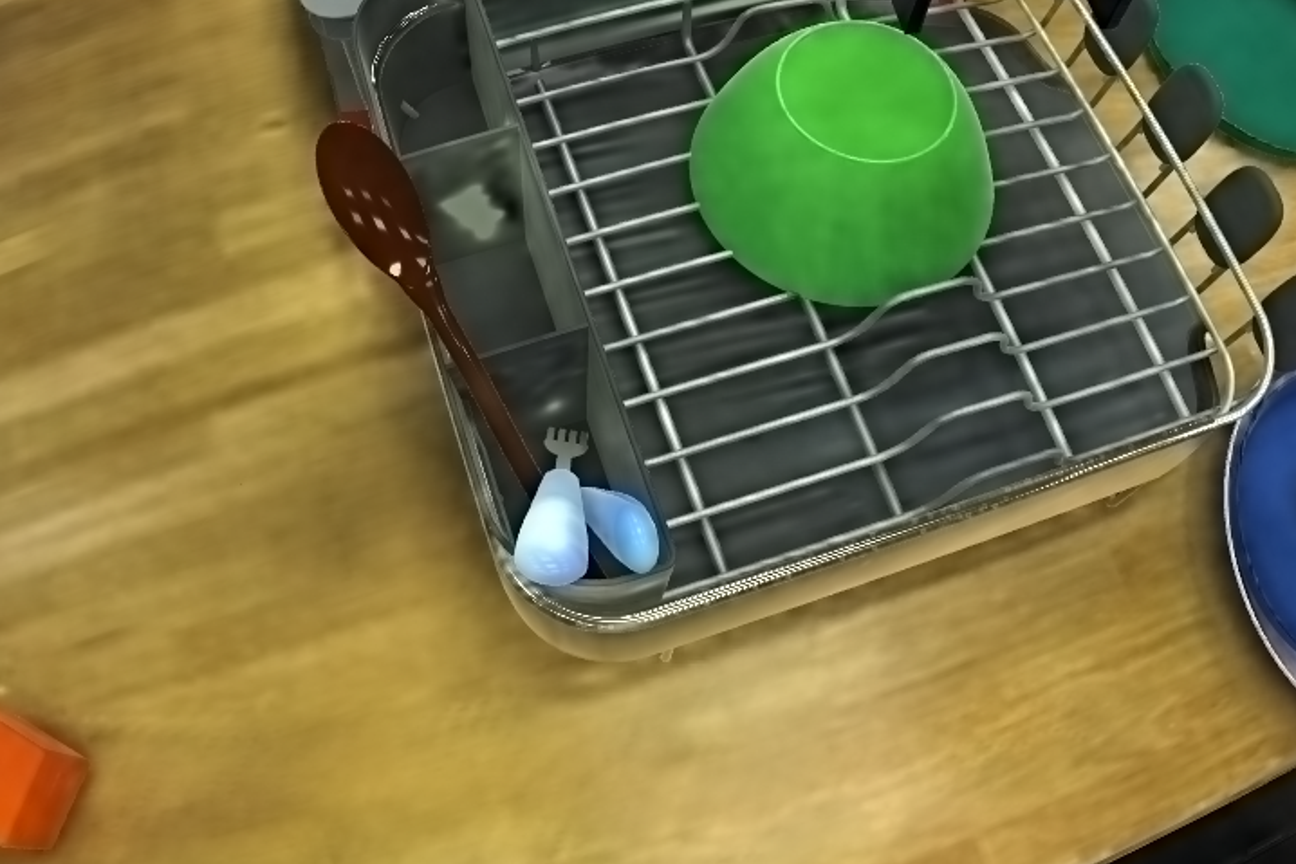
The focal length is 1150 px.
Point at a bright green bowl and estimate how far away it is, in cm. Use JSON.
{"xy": [856, 199], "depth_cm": 49.5}
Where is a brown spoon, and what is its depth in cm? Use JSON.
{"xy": [383, 211], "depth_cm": 38.6}
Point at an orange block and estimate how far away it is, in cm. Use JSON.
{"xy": [8, 758], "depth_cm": 44.5}
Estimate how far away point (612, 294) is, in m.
0.540
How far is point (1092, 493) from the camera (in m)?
0.483
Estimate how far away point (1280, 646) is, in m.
0.548
